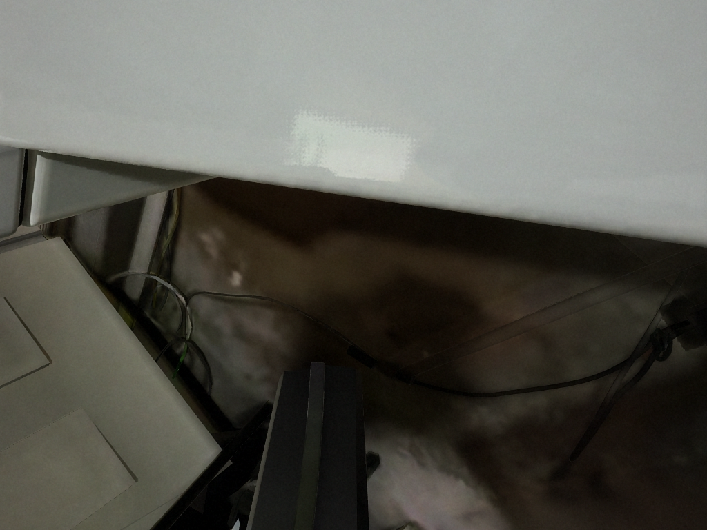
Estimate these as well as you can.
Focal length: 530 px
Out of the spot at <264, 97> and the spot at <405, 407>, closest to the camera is the spot at <264, 97>.
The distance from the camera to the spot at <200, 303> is 1.6 meters.
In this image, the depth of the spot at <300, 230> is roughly 1.2 meters.
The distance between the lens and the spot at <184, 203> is 1.4 meters.
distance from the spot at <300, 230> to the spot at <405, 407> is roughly 0.5 meters
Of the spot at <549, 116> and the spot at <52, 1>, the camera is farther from the spot at <52, 1>.
